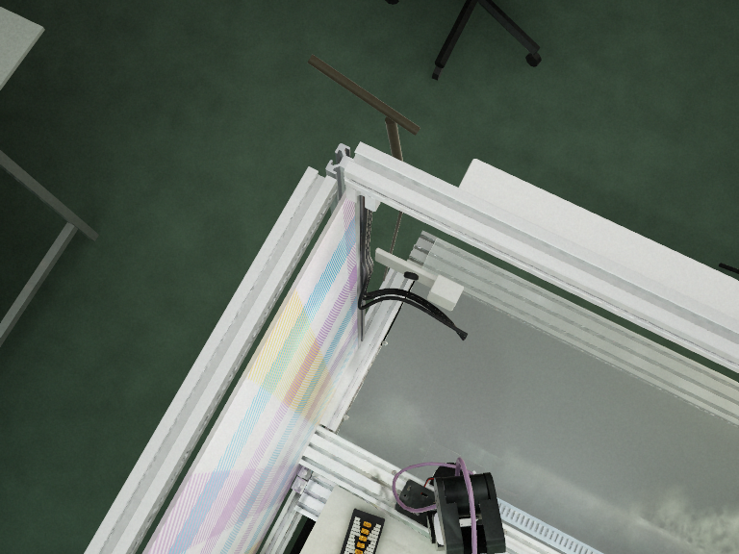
Need depth of the surface at (147, 244) from the camera. Report lengths in millimetres.
Answer:
2381
Give me the depth of the surface at (702, 268). Report lengths in millimetres.
Answer:
582
Distance between the surface at (252, 162) and the surface at (147, 244) please
Report lengths in millimetres.
Answer:
472
depth from camera for the surface at (334, 267)
Report lengths in millimetres.
Answer:
728
How far away does the surface at (252, 162) sit from the point where this was shot? Report lengths in millimetres.
Answer:
2466
Is distance camera to the surface at (666, 243) smaller than 5000 mm? (yes/no)
Answer:
yes
So how far away from us is the surface at (650, 264) in this picture? Report lengths in millimetres.
Answer:
582
